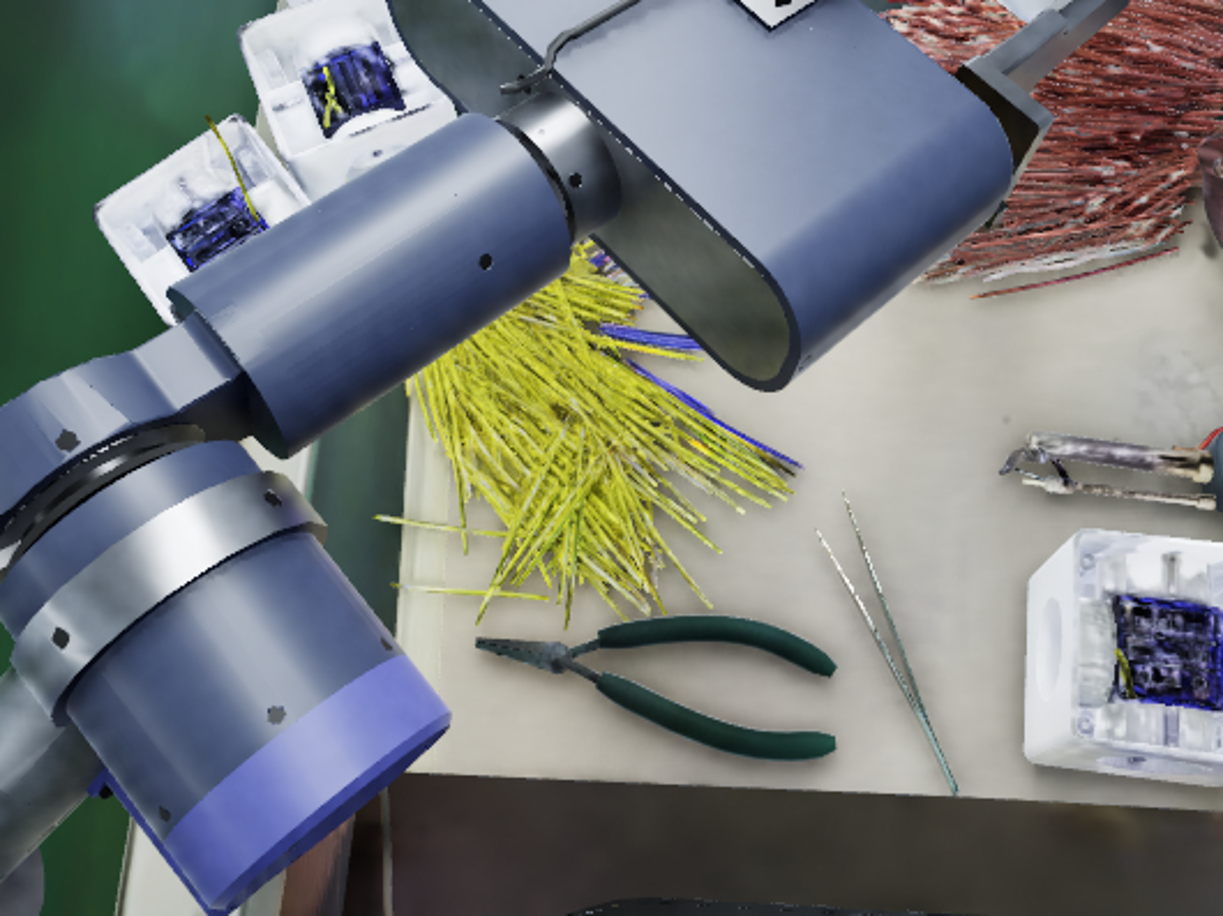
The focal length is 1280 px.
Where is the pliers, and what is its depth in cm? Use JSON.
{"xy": [559, 651], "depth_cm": 52.8}
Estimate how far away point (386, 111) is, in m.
0.57
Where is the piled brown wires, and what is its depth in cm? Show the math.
Position in the image: (1159, 111)
Edges: (1131, 158), (1135, 69)
Span in the image = √((1135 − 1131)² + (158 − 69)²) = 89 px
Physical span ≈ 3.9 cm
Depth = focal length × physical span / span in the image = 1280 × 3.9 / 89 = 56.1 cm
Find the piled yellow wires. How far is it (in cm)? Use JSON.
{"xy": [617, 400], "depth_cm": 57.2}
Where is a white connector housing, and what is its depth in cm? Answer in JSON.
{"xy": [1129, 647], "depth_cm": 46.4}
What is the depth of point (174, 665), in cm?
23.9
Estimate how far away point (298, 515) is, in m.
0.26
